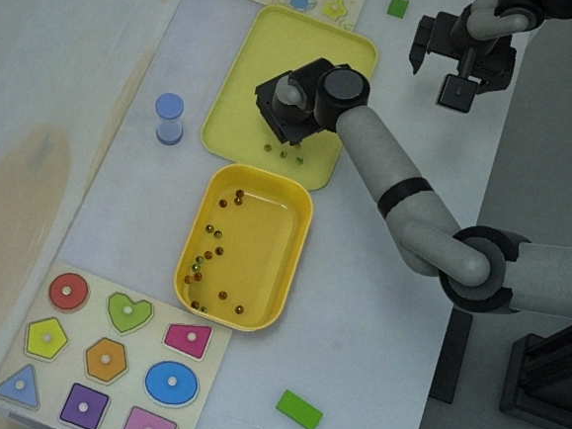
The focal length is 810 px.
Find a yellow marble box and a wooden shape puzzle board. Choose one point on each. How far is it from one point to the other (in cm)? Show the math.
Yellow marble box: pixel (271, 244), depth ≈ 119.4 cm
Wooden shape puzzle board: pixel (77, 325), depth ≈ 113.7 cm
Difference in the image plane ≈ 30.0 cm
Depth difference = 119.4 - 113.7 = 5.7 cm
Total distance = √(difference in the image plane² + depth difference²) = √(30.0² + 5.7²) = 30.5 cm
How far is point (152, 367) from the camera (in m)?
1.115
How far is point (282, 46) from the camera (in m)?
1.325
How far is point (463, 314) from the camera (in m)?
1.713
